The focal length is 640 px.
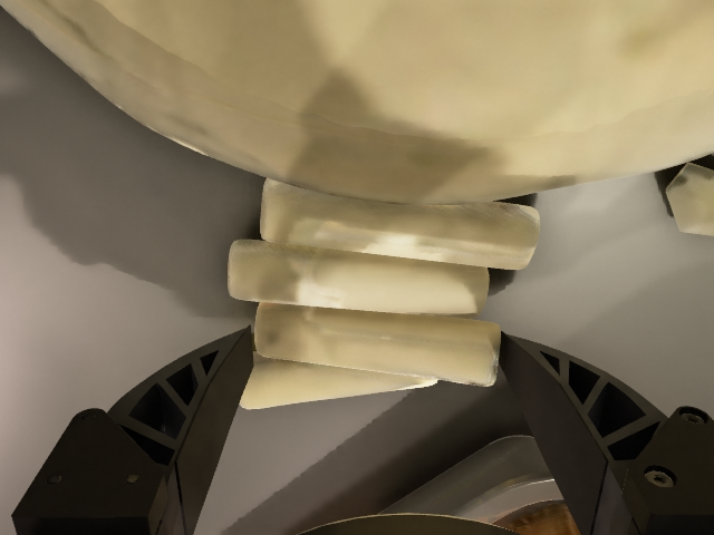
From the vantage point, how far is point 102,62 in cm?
14.5

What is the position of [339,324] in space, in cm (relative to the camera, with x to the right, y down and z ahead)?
(-0.5, 1.8, 20.3)

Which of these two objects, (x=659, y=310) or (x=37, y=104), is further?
(x=659, y=310)

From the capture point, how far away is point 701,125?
153 millimetres

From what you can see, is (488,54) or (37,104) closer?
(488,54)

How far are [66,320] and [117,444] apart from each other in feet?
0.348

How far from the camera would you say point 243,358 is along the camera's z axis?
7.70 inches

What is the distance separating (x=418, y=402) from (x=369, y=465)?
0.137ft

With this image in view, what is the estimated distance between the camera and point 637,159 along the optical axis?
0.529ft

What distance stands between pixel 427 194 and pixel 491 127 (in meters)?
0.026

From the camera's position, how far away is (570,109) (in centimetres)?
14.7

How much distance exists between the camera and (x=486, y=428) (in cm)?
25.7

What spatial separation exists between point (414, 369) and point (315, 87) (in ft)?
0.320

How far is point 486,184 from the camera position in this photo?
0.164 metres

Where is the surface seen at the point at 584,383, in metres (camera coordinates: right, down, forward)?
(0.063, 0.032, 0.177)

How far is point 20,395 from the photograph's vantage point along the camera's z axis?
0.805ft

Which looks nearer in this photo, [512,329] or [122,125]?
[122,125]
